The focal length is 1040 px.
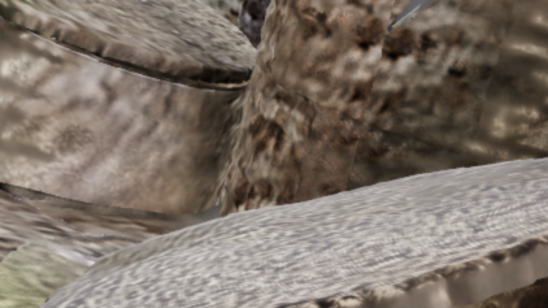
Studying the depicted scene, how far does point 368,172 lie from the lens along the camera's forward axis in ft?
1.581

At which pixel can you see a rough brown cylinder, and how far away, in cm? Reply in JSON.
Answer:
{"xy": [292, 30], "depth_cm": 51.0}

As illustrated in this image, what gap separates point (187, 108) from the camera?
60.2 centimetres

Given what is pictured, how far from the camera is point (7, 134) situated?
0.579 metres

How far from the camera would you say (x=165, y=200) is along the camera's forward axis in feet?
2.025

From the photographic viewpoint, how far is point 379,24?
18.51 inches

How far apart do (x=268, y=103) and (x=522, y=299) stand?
0.156m

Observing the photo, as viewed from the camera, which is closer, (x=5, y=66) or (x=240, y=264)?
(x=240, y=264)

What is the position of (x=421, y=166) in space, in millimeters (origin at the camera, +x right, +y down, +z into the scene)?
(67, 6, 474)

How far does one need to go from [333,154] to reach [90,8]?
0.203 m

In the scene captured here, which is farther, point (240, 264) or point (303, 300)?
point (240, 264)

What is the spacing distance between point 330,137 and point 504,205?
184mm

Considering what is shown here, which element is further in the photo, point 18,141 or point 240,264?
point 18,141

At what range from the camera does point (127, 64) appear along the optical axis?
662mm

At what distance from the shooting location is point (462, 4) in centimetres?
45.6

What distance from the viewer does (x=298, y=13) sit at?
50.6 cm

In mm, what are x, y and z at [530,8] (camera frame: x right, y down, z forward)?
(112, -64, 452)

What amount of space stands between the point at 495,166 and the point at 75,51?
0.848 ft
